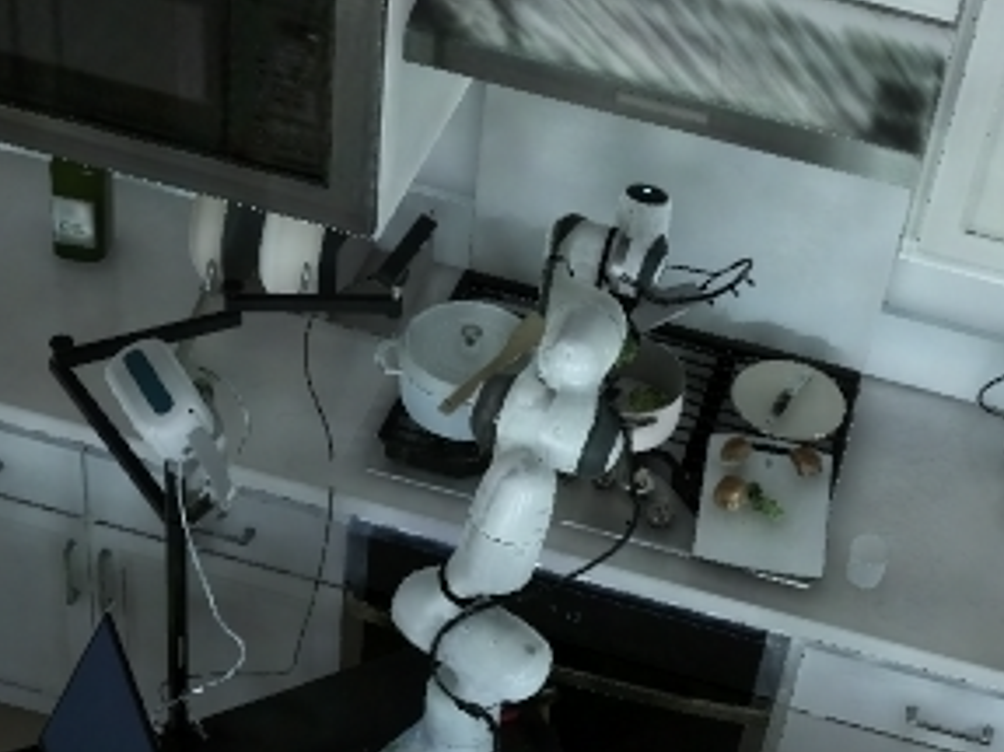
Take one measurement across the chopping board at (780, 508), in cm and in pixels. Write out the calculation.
Physical size ≈ 21.7 cm
Opposite edges: (700, 497), (829, 515)
Size in pixels = √((829 - 700)² + (515 - 497)²) = 130 px
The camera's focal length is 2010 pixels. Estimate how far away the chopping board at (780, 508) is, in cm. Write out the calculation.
Depth = focal length × physical size / size in pixels = 2010 × 21.7 / 130 = 335.5 cm
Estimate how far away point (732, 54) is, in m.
2.858
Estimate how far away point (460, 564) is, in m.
2.792
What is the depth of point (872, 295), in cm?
360.9
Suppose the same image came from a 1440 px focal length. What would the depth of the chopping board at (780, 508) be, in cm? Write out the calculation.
Depth = focal length × physical size / size in pixels = 1440 × 21.7 / 130 = 240.4 cm
